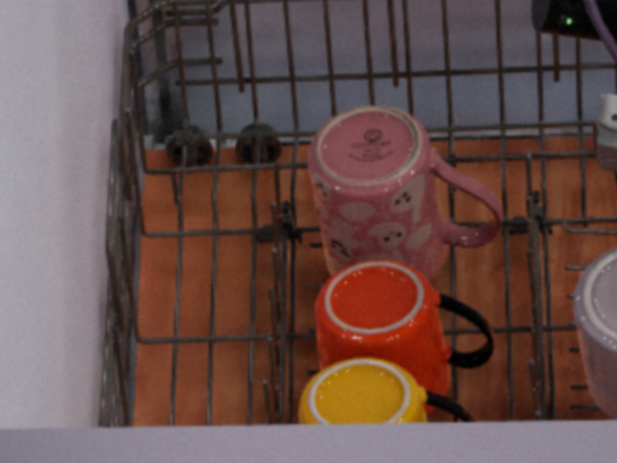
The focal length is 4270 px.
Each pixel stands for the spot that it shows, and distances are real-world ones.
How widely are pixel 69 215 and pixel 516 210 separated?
55.9cm

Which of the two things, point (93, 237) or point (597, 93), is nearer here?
point (93, 237)

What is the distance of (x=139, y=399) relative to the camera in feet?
10.001

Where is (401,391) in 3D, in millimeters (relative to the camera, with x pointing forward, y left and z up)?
(2867, -62, -108)

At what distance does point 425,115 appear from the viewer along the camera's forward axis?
3.308 m

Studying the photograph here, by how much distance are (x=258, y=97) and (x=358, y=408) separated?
0.493m

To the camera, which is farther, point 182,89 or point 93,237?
point 182,89

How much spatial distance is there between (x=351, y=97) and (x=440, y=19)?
0.105 m

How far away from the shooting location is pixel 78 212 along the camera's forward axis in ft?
9.074

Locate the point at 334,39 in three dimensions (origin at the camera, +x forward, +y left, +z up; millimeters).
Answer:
(3253, -20, 146)

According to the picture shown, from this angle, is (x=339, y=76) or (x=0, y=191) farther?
(x=339, y=76)

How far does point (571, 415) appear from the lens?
118.80 inches

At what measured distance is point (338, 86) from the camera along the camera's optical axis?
3287 millimetres

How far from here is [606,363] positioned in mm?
2743

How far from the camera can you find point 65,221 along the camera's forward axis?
2674mm

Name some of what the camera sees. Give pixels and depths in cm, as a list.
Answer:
- orange cup [349,306]: 293.2 cm
- pink cup [388,215]: 298.3 cm
- grey wire dish rack [256,141]: 317.8 cm

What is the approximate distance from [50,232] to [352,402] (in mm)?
361

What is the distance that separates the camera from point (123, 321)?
2.912m
